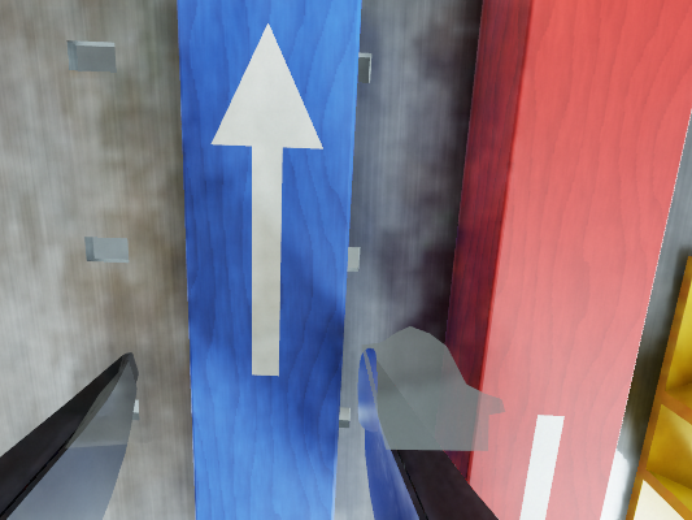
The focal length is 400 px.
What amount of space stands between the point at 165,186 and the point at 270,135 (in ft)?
0.148

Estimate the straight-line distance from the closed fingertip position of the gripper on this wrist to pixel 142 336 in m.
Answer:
0.037

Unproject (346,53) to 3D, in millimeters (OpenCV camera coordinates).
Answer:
(0, -38, 76)

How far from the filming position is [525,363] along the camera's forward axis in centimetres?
9.2

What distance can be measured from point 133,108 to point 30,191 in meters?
0.037

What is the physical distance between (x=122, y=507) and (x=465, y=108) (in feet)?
0.526

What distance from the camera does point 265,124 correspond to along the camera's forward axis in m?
0.078

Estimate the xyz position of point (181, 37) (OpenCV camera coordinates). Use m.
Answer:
(-0.031, -0.041, 0.073)

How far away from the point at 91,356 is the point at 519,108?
12.9 centimetres

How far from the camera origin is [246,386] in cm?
8.9

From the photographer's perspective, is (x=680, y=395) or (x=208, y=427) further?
(x=680, y=395)

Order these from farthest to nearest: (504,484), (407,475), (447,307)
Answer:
(447,307), (504,484), (407,475)

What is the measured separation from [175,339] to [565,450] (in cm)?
10.5

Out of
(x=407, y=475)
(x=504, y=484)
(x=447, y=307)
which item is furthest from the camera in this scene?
(x=447, y=307)

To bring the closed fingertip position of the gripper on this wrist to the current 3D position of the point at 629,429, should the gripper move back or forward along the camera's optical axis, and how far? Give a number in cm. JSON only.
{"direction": "forward", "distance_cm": 2.2}

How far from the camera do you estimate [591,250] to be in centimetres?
8.7

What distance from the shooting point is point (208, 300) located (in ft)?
0.278

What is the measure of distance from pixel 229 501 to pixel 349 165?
0.273 feet

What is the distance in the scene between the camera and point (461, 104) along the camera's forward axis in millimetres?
107

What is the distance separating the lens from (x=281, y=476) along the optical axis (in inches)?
3.73

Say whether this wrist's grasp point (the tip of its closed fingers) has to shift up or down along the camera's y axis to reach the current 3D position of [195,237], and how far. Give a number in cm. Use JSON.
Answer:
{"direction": "up", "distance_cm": 3.3}

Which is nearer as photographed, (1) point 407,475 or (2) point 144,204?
(1) point 407,475

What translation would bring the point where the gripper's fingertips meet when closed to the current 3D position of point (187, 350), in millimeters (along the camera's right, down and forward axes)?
(-22, -1, 9)

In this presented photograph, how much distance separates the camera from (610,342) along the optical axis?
0.300ft

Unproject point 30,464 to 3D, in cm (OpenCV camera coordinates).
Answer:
(-5.4, 3.5, 6.7)

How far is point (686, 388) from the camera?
12.2cm
